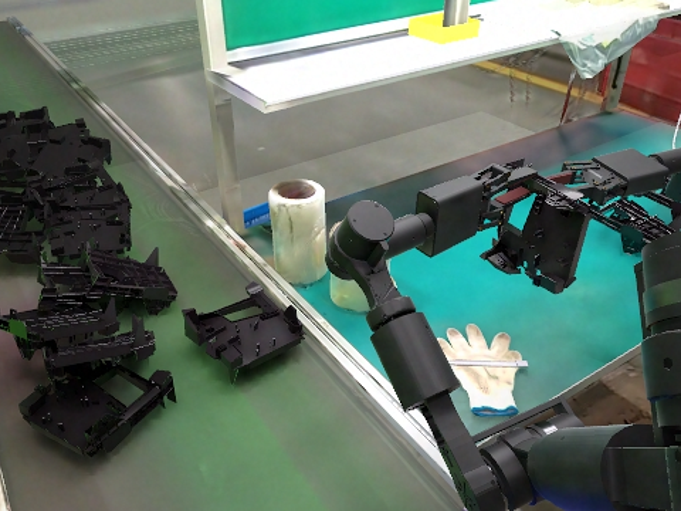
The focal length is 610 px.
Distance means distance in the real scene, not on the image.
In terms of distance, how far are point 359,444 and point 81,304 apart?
60.4cm

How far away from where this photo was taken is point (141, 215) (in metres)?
1.518

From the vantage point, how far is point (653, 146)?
189.2cm

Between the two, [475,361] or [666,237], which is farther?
[475,361]

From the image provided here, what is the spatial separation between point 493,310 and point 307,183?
1.504 ft

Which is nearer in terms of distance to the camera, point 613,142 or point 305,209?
point 305,209

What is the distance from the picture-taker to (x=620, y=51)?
1.589m

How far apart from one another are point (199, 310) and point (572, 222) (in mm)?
705

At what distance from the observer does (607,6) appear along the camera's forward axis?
1.675 metres

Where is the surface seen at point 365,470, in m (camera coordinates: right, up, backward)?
(0.036, -0.314, -0.890)

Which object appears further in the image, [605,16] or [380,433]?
[605,16]

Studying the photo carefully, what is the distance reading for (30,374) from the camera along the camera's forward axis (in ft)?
3.459

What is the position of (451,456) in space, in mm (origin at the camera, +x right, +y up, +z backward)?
(119, -215, -655)

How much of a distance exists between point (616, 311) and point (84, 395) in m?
0.997

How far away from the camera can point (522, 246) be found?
101.7cm

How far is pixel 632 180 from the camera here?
1.077m

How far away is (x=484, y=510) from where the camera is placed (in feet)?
2.061
